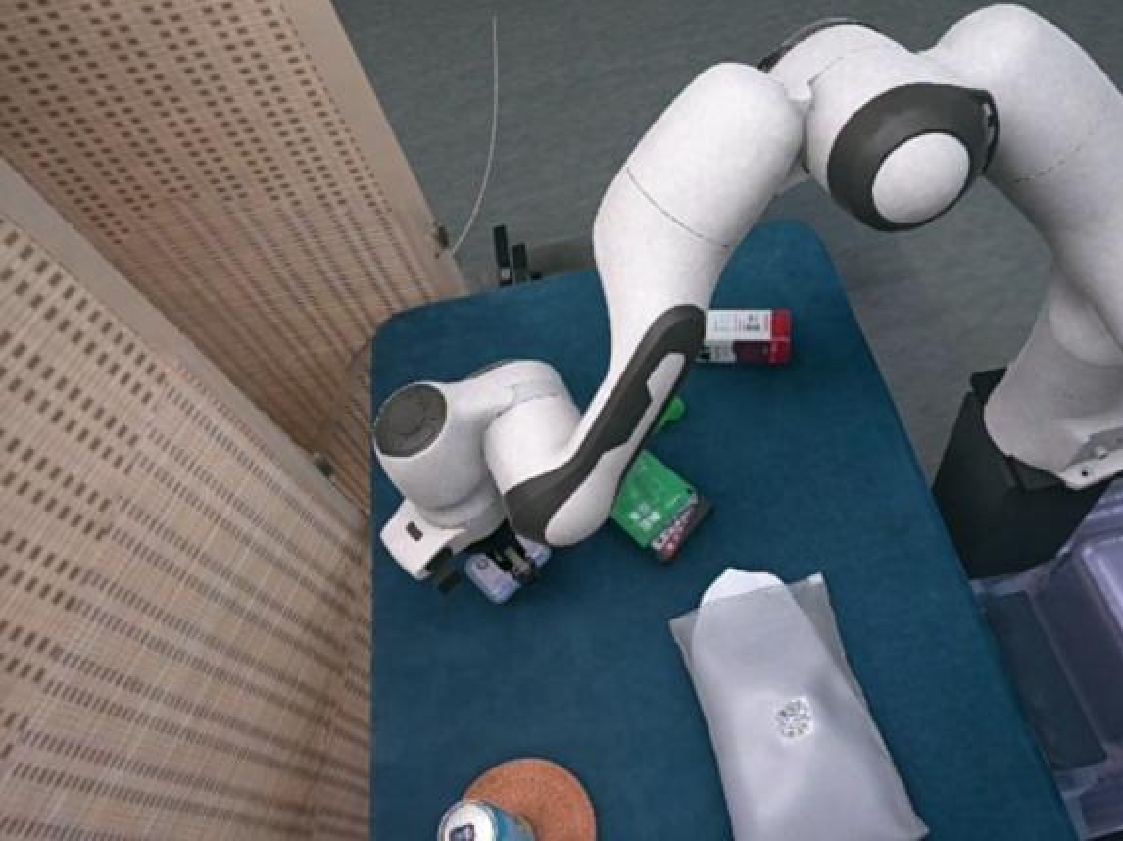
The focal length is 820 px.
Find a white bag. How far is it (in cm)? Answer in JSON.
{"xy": [781, 655], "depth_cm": 86.5}
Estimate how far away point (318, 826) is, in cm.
116.6
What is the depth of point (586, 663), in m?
0.952
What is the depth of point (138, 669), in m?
0.805
